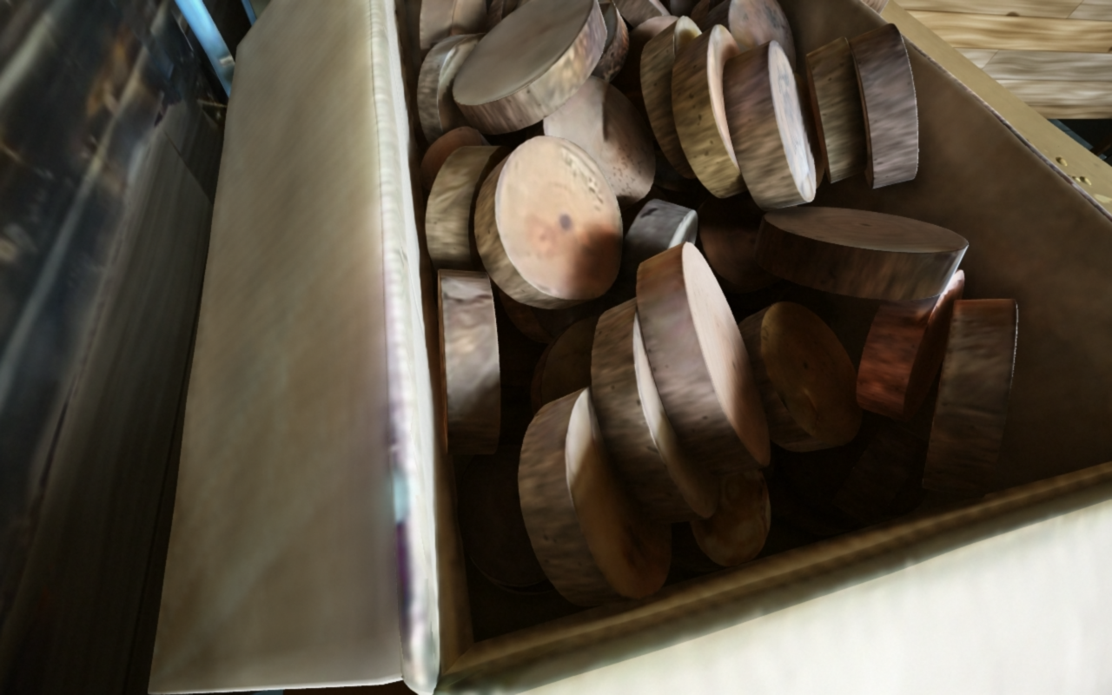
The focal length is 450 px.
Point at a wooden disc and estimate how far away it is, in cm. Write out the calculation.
Position in the image: (873, 71)
Edges: (876, 28), (896, 183)
Size in the image = √((896 - 876)² + (183 - 28)²) = 156 px
Physical size ≈ 6.8 cm
Depth = focal length · physical size / size in the image = 450 · 6.8 / 156 = 19.6 cm
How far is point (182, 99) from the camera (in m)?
0.426
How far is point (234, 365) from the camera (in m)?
0.152
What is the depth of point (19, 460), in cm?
22.1
